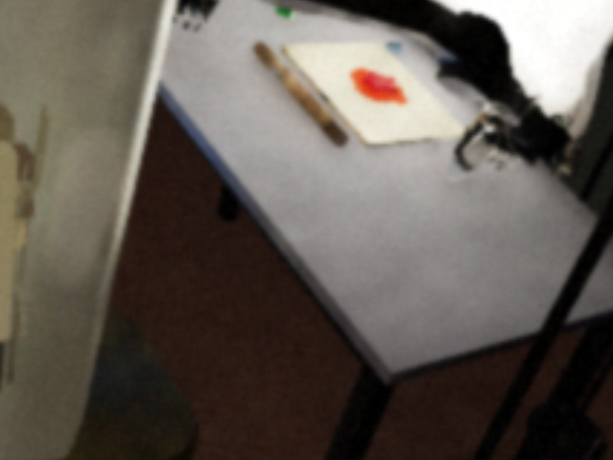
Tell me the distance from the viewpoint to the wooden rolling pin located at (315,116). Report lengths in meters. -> about 1.89 m
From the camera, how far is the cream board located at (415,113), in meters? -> about 2.01 m
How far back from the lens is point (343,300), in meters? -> about 1.56 m
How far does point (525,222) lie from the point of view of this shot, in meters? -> about 1.84 m
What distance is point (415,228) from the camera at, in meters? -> about 1.74 m
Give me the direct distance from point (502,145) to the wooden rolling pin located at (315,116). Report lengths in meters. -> about 0.32 m
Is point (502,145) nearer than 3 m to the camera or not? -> yes
